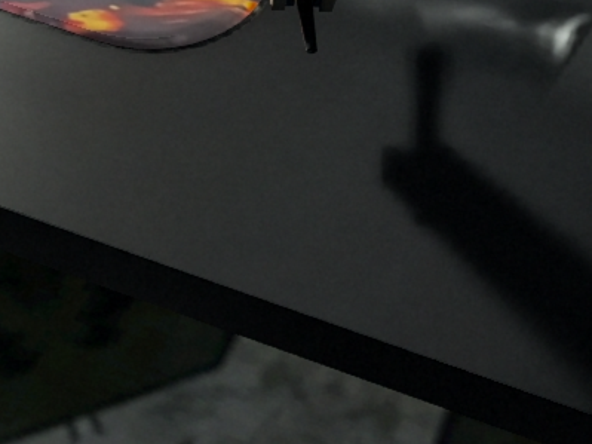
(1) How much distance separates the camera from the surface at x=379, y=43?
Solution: 0.395 m
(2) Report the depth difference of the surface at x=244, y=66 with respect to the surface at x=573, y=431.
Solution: 0.071 m
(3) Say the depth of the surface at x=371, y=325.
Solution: 0.319 m
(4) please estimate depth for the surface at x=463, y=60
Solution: 0.392 m
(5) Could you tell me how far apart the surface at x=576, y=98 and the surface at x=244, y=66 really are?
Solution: 0.121 m
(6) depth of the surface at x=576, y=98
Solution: 0.382 m
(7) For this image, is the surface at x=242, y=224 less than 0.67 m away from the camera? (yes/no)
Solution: Yes
